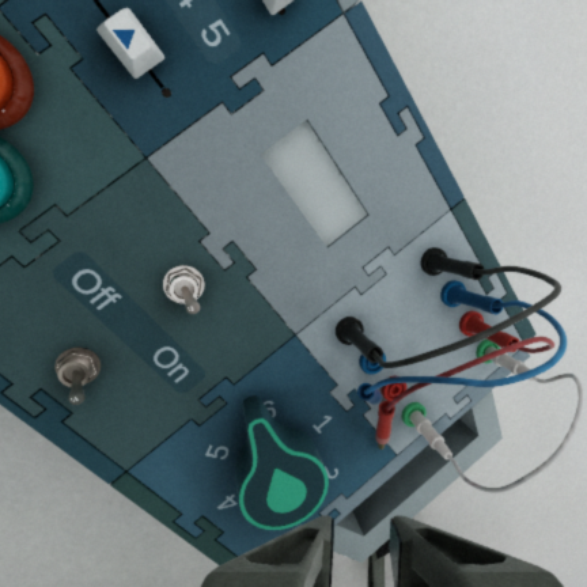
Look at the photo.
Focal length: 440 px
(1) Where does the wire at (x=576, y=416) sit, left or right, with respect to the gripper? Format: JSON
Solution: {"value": "right"}
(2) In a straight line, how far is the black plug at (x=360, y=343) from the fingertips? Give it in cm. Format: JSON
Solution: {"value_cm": 7.8}
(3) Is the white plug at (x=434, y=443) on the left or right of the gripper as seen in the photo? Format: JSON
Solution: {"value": "right"}
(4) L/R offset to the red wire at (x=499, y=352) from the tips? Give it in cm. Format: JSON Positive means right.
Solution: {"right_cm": 5.1}
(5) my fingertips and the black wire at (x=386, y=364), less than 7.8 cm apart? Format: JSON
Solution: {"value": true}
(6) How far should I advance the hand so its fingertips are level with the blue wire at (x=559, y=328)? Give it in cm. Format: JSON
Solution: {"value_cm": 1.4}
